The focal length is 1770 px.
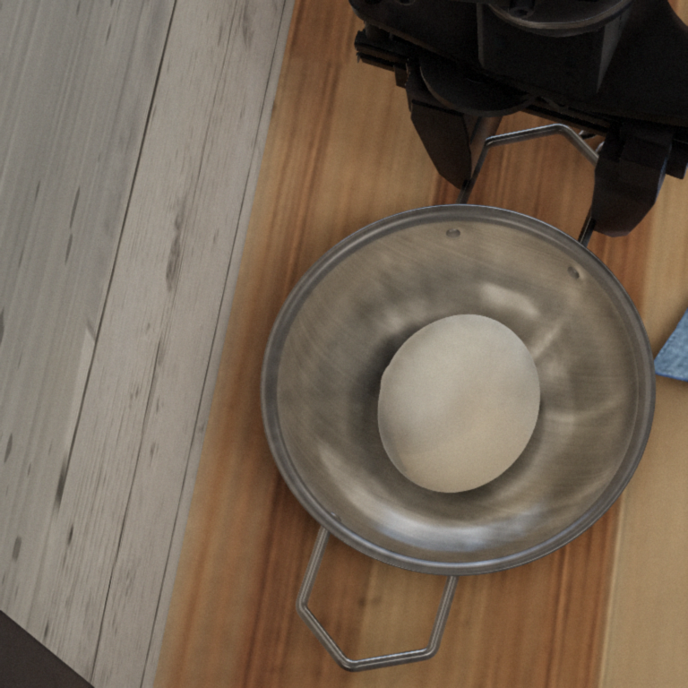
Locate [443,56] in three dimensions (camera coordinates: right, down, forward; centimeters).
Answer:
(2.4, -6.8, 41.9)

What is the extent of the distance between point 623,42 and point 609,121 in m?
0.022

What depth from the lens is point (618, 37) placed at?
0.405m

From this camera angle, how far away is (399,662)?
41.7 centimetres

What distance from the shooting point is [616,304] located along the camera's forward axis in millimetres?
445

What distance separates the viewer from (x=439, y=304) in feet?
1.563

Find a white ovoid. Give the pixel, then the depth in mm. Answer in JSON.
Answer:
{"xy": [487, 387], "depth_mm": 433}

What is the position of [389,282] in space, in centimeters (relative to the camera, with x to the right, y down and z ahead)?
(1.2, -1.6, 47.3)

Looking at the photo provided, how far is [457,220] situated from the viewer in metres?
0.458

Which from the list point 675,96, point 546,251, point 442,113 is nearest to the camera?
point 675,96

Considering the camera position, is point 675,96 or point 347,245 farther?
point 347,245

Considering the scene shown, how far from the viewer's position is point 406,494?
1.512 ft

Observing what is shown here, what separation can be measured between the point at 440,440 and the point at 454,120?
0.078m

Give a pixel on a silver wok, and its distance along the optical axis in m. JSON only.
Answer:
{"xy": [383, 265], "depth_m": 0.468}

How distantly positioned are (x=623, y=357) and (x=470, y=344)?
0.044 m

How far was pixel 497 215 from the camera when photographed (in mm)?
456

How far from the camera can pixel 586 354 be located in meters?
0.464

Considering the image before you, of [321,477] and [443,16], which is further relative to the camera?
[321,477]

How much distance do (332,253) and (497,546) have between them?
0.086 metres
